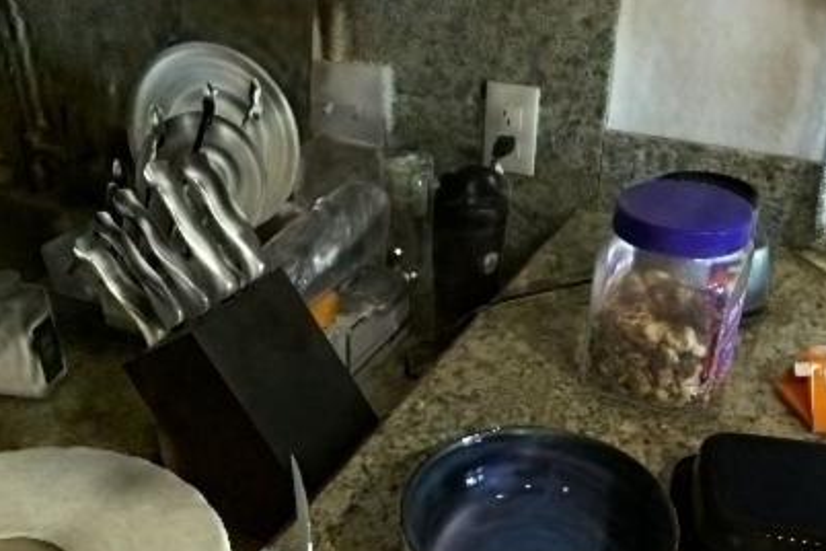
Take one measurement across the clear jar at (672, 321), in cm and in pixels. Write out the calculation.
Actual size ≈ 13.3 cm
Edge pixels: (587, 311), (737, 330)
Size in pixels = √((737 - 587)² + (330 - 311)²) = 151 px
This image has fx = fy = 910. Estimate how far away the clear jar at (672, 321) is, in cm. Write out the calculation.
Depth = focal length × actual size / size in pixels = 910 × 13.3 / 151 = 80.2 cm
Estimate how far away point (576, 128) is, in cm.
114.4
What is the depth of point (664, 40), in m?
1.062
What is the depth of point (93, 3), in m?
1.389
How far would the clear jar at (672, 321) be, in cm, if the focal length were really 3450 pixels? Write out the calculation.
Depth = focal length × actual size / size in pixels = 3450 × 13.3 / 151 = 303.9 cm
